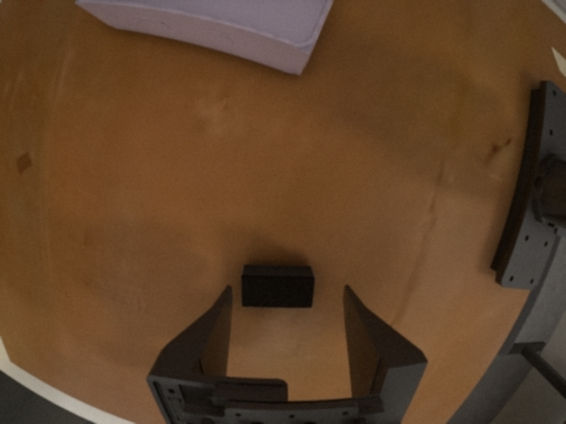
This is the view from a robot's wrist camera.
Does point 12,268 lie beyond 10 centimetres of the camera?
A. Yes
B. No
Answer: A.
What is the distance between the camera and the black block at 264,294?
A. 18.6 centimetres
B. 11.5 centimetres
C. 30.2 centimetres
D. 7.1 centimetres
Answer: A.
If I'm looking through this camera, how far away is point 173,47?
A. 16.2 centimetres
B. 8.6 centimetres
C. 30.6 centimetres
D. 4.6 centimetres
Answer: A.
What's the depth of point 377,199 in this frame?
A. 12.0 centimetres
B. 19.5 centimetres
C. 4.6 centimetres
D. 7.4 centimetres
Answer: B.
